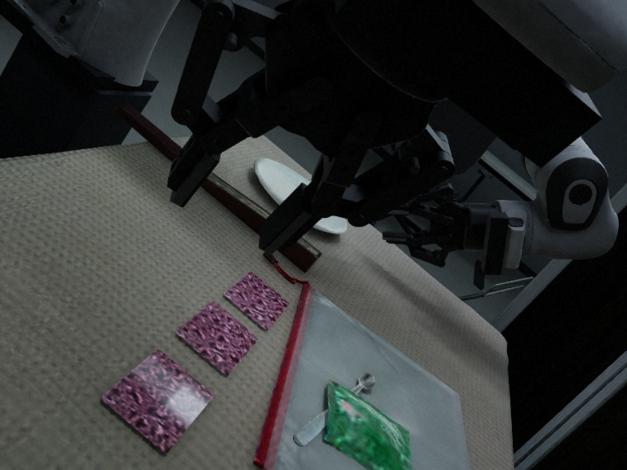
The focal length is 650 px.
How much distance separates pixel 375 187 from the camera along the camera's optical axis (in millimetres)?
337

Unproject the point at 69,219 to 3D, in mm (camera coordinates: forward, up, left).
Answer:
(587, 14, 220)

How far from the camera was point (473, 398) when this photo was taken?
2.816 feet

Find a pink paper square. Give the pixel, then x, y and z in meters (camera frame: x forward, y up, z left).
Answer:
(160, 407), at (0.466, -0.123, 0.109)

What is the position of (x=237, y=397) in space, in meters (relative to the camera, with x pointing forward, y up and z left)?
(0.536, -0.134, 0.063)

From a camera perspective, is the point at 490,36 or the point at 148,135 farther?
the point at 148,135

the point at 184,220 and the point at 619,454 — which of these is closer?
the point at 184,220

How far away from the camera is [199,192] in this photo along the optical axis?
2.708ft

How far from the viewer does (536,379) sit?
1.406 metres

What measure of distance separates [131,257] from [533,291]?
1292mm

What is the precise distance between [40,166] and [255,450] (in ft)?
1.132

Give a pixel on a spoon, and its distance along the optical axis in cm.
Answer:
(310, 432), 55.2 cm

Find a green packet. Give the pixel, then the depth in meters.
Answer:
(349, 431), 0.579 meters

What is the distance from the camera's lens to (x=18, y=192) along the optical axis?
57.1 cm

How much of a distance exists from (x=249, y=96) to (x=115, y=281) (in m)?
0.318

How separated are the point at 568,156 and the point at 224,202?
49.5 cm

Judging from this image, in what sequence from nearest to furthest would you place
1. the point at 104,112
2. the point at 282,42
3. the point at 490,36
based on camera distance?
the point at 490,36, the point at 282,42, the point at 104,112

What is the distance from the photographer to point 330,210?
0.322 m

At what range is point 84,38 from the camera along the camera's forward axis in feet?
2.834

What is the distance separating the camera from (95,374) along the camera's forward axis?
454 millimetres

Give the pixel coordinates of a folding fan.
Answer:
[242, 204]

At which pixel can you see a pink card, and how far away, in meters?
(233, 346), 0.588 meters
